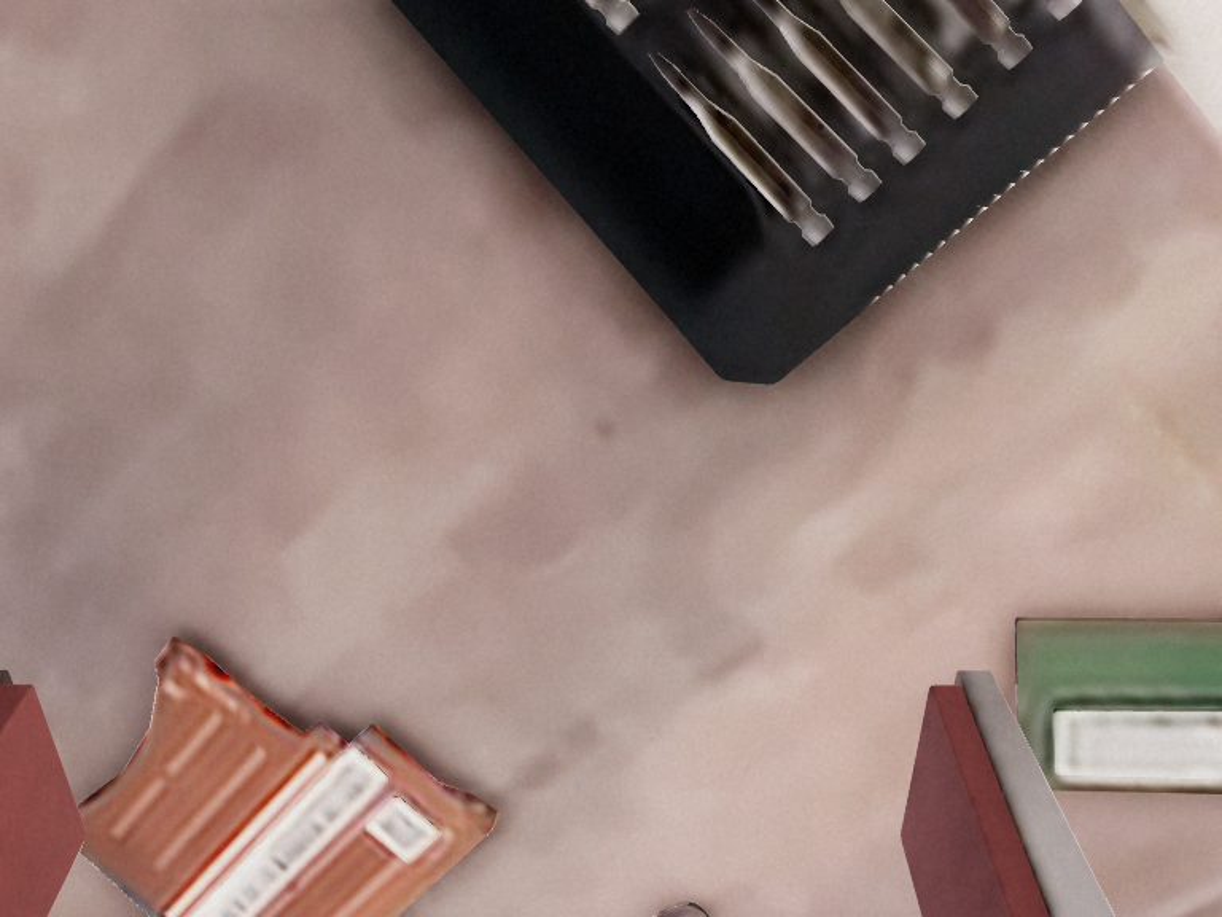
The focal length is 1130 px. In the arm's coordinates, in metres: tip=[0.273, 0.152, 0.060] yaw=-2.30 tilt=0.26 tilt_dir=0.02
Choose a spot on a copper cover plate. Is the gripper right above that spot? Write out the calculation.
Copper cover plate: pixel (381, 838)
Where the gripper would land: (597, 532)
Error right in the image ≈ -0.039 m
Error up in the image ≈ -0.062 m
Image right, in the arm's axes = (cos(yaw), sin(yaw)) = (cos(-2.30), sin(-2.30)) = (-0.666, -0.746)
Image up, in the arm's axes = (-sin(yaw), cos(yaw)) = (0.746, -0.666)
Move = error right × image right + error up × image up = -0.039 × (-0.666, -0.746) + (-0.062) × (0.746, -0.666) = (-0.020, 0.070) m
Goal = tip + move = (0.273, 0.152) + (-0.020, 0.070) = (0.253, 0.222) m
Distance to move = √((-0.020)² + 0.070²) = 0.073 m
Lined up (within 0.02 m)? 0.073 ≥ 0.02, so no
